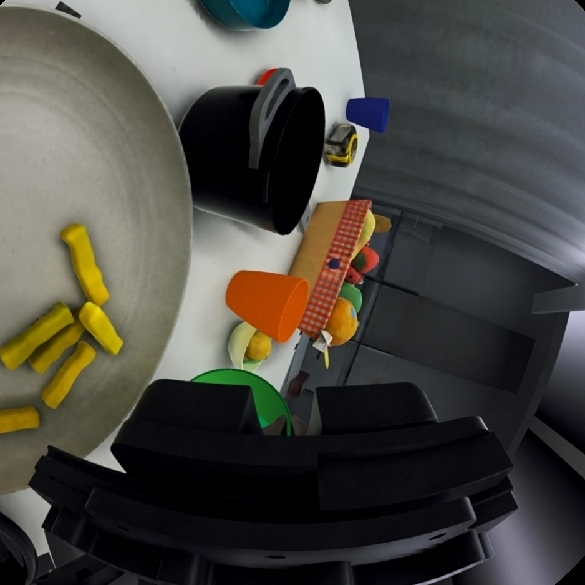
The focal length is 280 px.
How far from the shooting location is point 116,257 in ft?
0.520

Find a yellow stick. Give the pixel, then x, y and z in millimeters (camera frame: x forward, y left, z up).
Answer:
[95,290], at (138, 119, 0)

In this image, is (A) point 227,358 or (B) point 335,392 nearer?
(B) point 335,392

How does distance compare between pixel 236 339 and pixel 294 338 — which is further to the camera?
pixel 294 338

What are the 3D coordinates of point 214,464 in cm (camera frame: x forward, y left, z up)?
(3.1, 1.0, -2.3)

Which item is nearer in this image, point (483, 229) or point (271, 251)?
point (271, 251)

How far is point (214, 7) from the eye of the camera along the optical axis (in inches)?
4.67

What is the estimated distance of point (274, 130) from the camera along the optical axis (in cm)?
13.3

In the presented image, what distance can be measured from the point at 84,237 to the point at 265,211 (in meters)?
0.109

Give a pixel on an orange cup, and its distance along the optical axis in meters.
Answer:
(270, 291), 0.288 meters

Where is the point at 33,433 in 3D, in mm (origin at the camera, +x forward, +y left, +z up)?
(110, 172, -97)

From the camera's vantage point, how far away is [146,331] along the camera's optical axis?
0.188 meters

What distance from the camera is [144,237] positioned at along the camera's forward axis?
17.2cm

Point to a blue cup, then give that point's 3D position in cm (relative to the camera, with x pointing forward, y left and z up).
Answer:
(362,116), at (45.4, -13.9, 34.4)

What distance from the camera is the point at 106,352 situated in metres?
0.170

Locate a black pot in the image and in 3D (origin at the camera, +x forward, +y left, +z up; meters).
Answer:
(257,151), at (0.135, 0.019, 0.076)

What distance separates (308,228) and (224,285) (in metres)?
0.237

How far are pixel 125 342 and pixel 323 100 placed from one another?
43.0cm

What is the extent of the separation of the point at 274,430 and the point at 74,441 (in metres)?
0.158

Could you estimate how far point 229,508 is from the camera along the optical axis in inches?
1.18

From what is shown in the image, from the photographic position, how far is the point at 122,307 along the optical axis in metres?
0.176
